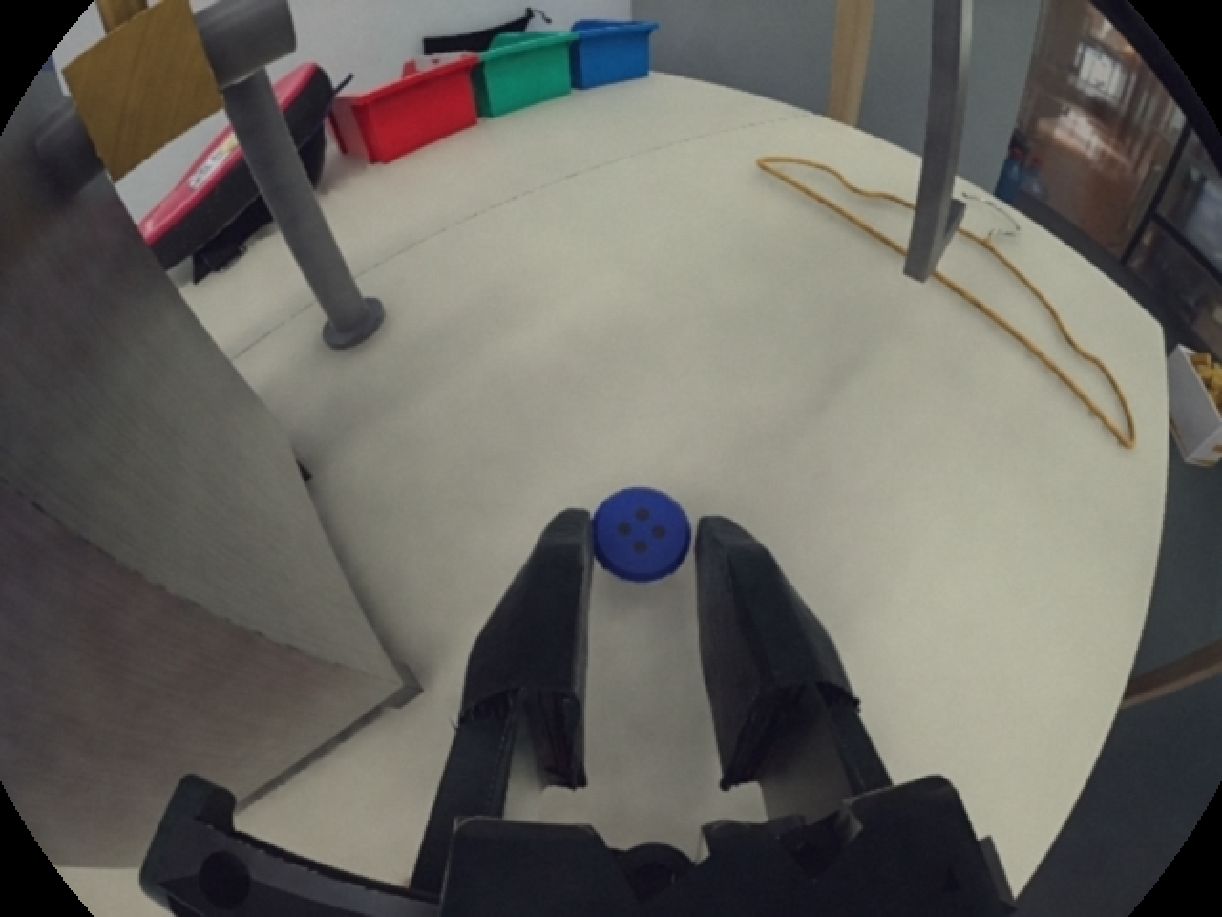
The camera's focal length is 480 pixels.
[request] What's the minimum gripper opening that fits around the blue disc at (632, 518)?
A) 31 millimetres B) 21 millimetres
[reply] B
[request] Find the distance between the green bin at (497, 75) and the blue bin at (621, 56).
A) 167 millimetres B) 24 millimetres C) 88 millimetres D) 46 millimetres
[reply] A
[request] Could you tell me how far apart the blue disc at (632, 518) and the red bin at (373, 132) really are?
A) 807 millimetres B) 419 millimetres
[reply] B
